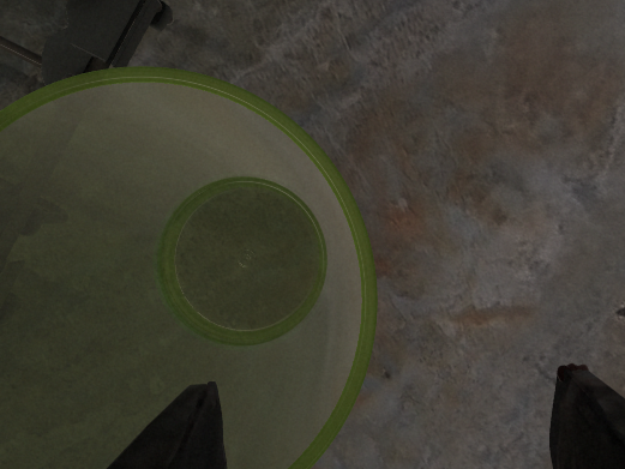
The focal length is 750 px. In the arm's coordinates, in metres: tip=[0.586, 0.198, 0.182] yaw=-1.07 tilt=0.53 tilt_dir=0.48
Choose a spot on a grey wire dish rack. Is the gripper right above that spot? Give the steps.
Grey wire dish rack: pixel (86, 48)
Where the gripper would land: (361, 287)
Offset right in the picture ≈ -0.067 m
Offset up in the picture ≈ 0.070 m
Picture right, in the arm's axes = (cos(yaw), sin(yaw)) = (cos(-1.07), sin(-1.07)) = (0.480, -0.877)
Picture up, in the arm's axes = (-sin(yaw), cos(yaw)) = (0.877, 0.480)
Move = offset right × picture right + offset up × picture up = -0.067 × (0.480, -0.877) + 0.070 × (0.877, 0.480) = (0.029, 0.092) m
Goal = tip + move = (0.586, 0.198) + (0.029, 0.092) = (0.615, 0.290) m
Length of the move = √(0.029² + 0.092²) = 0.096 m
Lined up (within 0.02 m)? 0.096 ≥ 0.02, so no
